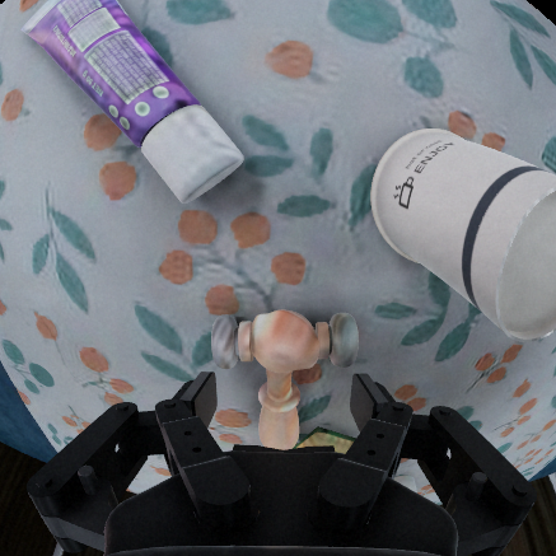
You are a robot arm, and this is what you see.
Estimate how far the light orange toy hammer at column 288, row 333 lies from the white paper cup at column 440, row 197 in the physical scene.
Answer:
0.09 metres
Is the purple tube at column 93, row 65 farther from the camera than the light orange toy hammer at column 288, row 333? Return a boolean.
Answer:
False
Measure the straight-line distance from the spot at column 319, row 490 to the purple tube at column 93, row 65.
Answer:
0.16 metres
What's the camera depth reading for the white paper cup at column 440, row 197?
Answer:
0.08 metres
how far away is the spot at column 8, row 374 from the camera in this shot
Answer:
0.20 metres
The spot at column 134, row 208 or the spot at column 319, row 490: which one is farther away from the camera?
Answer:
The spot at column 134, row 208
